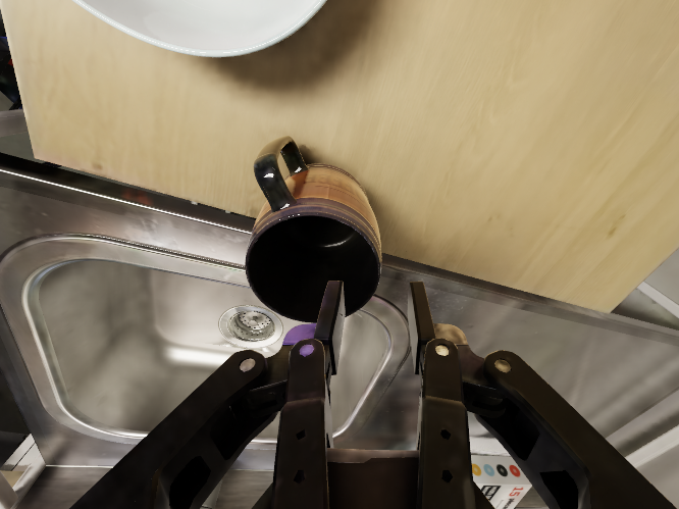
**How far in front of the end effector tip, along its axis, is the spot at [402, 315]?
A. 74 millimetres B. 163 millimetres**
B.

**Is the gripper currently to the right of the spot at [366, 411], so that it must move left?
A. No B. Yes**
B.

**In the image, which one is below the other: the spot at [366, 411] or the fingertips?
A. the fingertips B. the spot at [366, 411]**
B.

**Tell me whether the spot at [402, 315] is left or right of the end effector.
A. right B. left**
A.

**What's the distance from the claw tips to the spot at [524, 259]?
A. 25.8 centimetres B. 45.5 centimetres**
A.

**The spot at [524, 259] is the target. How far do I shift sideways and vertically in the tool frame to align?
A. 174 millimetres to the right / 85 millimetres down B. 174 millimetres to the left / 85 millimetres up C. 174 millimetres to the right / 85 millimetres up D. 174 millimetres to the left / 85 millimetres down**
A.

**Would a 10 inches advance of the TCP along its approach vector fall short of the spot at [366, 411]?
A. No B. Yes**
A.

